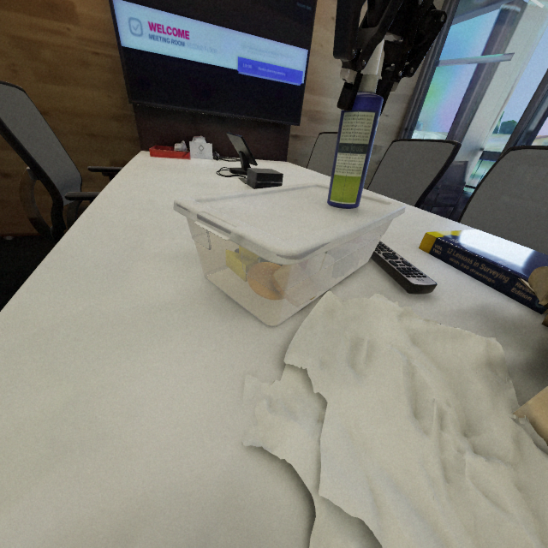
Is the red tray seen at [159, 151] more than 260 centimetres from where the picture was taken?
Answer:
no
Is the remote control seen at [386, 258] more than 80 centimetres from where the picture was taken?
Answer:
no
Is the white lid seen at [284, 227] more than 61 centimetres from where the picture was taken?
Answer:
no
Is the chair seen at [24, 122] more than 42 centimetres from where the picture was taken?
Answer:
yes
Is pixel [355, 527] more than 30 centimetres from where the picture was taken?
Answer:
no
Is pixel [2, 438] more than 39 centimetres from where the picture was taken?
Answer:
no
